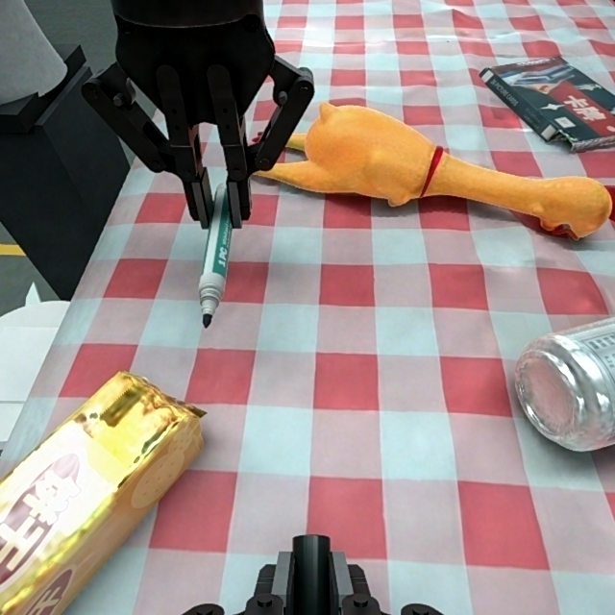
What move in the gripper's own frame would carry the fingertips to the orange rubber chicken at pixel 405,156? (in meters) -> Right 0.075m; up 0.248m; forward 0.142m.
How far apart are the jaw tips and the gold biscuit package at pixel 121,476? (in meters) -> 0.097m.
